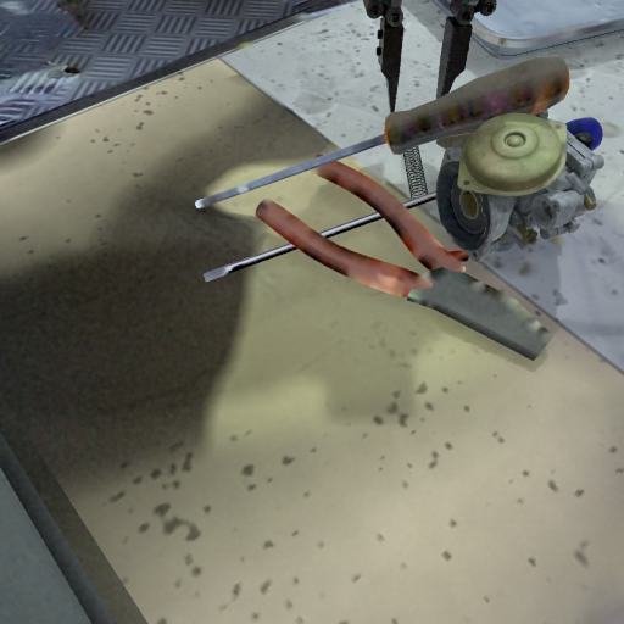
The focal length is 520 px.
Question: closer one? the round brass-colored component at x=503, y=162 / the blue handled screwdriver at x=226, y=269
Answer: the round brass-colored component

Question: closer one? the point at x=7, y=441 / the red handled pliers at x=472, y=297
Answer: the point at x=7, y=441

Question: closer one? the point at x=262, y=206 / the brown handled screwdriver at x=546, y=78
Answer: the brown handled screwdriver at x=546, y=78

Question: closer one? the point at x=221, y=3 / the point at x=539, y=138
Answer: the point at x=539, y=138

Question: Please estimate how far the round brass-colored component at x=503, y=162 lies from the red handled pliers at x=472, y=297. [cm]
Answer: 7.6 centimeters

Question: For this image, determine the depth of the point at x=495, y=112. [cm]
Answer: 28.4 centimeters

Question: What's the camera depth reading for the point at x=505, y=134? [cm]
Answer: 26.9 centimeters

